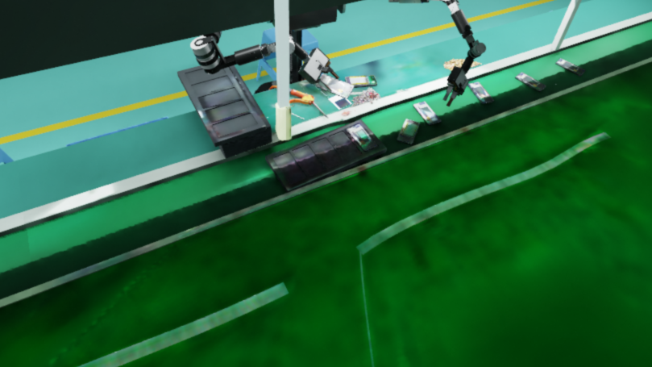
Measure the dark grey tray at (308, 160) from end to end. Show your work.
Physical size ≈ 52.5 cm
Opposite edges: (275, 175), (376, 136)
Size in the image = √((376 − 275)² + (175 − 136)²) = 108 px
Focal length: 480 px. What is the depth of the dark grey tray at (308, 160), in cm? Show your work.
Depth = focal length × physical size / size in the image = 480 × 52.5 / 108 = 233.3 cm
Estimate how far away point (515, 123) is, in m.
2.513
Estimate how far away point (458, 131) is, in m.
2.421
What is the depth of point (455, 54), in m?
2.891
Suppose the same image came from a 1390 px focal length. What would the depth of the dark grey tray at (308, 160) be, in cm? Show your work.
Depth = focal length × physical size / size in the image = 1390 × 52.5 / 108 = 675.7 cm
